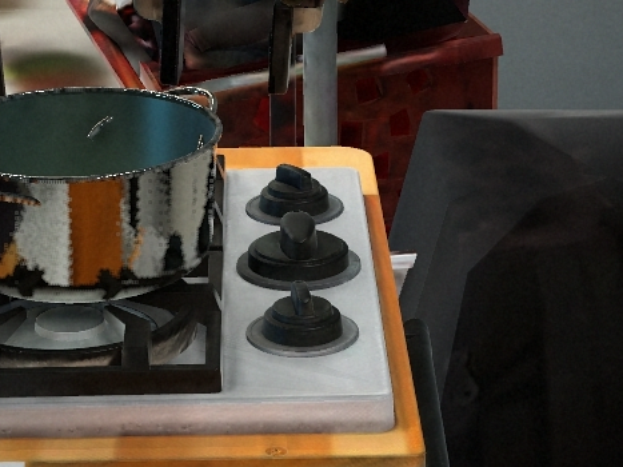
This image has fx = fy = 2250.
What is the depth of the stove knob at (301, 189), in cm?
117.7
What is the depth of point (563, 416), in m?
1.61
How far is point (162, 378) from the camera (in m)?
0.95
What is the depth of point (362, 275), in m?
1.07
